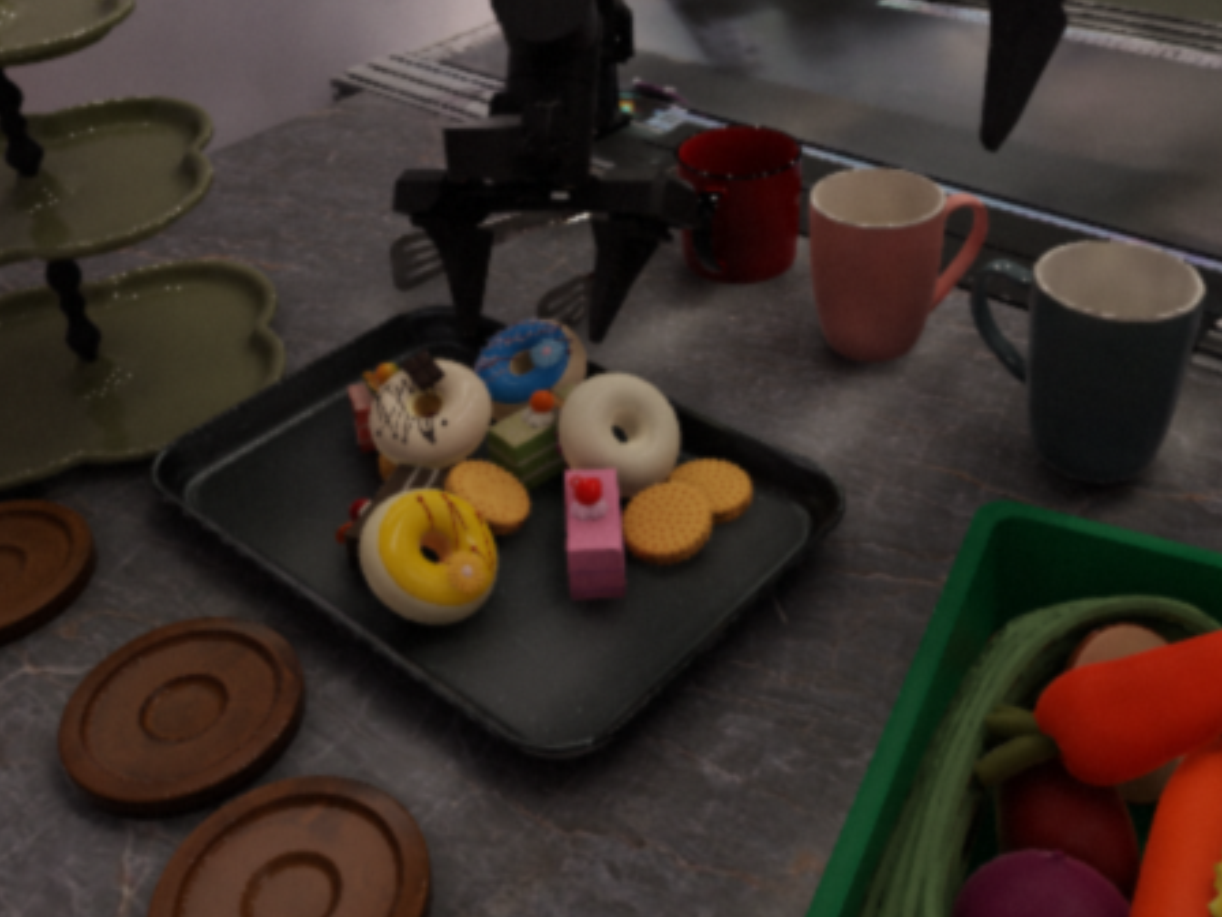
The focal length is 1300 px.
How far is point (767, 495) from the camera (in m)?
0.714
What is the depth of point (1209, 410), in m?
0.761
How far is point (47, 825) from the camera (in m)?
0.561
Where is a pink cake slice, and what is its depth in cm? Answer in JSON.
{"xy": [601, 544], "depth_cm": 64.1}
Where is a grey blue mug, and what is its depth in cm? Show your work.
Pixel: (1136, 331)
Edges: (1046, 461), (1101, 240)
Size in pixels = √((1101 - 1046)² + (461 - 240)²) = 228 px
True size ≈ 12.4 cm
Distance = focal length · true size / size in pixels = 1300 · 12.4 / 228 = 70.7 cm
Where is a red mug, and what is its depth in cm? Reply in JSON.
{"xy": [759, 178], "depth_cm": 87.2}
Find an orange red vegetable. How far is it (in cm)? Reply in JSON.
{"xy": [1130, 697], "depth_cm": 47.1}
